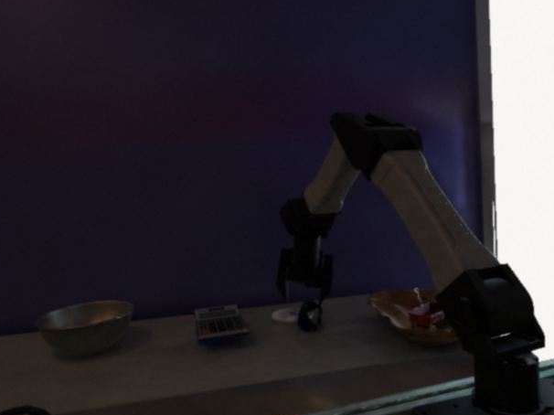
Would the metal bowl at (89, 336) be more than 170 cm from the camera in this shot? no
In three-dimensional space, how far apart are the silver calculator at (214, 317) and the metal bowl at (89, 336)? 25.2 cm
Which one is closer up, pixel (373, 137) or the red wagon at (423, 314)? pixel (373, 137)
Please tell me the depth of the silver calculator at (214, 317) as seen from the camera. 91.1 cm
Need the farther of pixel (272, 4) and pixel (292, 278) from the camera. pixel (272, 4)
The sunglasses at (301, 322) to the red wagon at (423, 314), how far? 26.3 cm
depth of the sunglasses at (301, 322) 92.4 cm
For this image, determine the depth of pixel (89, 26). 103.9 cm
